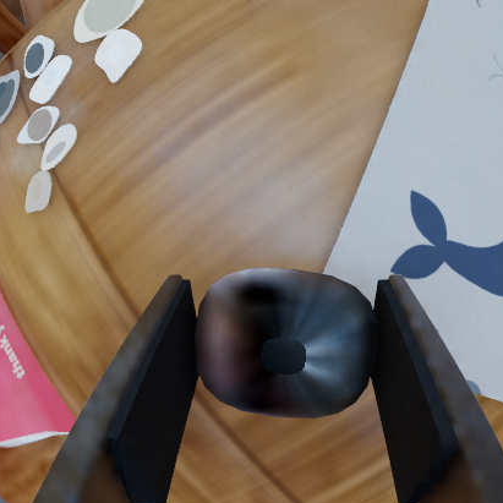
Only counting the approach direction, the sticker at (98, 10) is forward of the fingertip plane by 5.1 inches.
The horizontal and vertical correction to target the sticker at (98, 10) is 4.8 inches to the left and 5.3 inches up.
